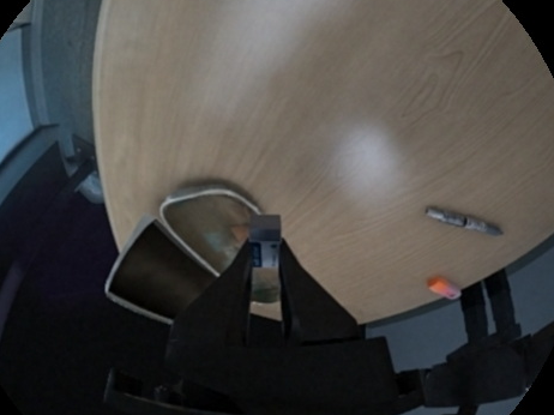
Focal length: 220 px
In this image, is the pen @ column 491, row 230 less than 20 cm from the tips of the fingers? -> no
